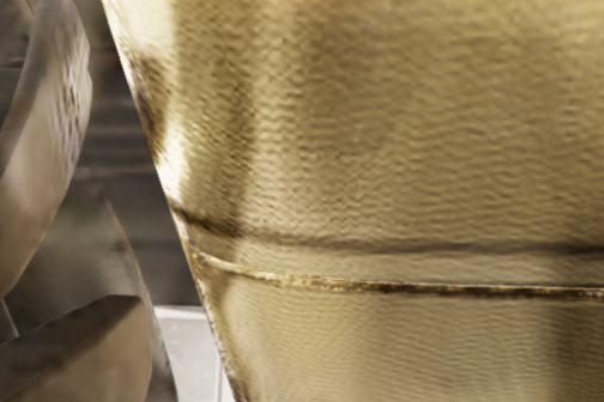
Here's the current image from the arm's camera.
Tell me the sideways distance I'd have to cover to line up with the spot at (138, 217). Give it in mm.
Left: 46 millimeters

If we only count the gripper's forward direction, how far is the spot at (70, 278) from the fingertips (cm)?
2.3 centimeters

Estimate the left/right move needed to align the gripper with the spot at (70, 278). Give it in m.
Left: 0.058 meters

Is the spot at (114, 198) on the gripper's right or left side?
Left

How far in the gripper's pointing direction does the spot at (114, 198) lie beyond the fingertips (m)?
0.016 meters

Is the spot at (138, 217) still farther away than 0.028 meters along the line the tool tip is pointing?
No

